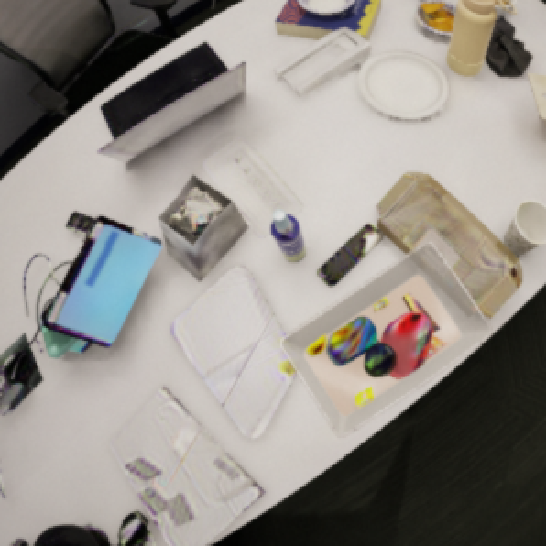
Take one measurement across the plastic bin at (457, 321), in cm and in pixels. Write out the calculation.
Actual size ~ 20.0 cm
Edges: (352, 289), (418, 388)
Size in pixels = sqrt((418 - 352)**2 + (388 - 289)**2) = 119 px
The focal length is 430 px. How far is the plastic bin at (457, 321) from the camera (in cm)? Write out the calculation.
Depth = focal length * actual size / size in pixels = 430 * 20.0 / 119 = 72.3 cm
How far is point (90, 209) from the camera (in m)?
1.01
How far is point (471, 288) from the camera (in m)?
0.72
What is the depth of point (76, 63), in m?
1.50
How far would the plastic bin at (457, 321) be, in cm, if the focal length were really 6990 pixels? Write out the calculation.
Depth = focal length * actual size / size in pixels = 6990 * 20.0 / 119 = 1174.8 cm
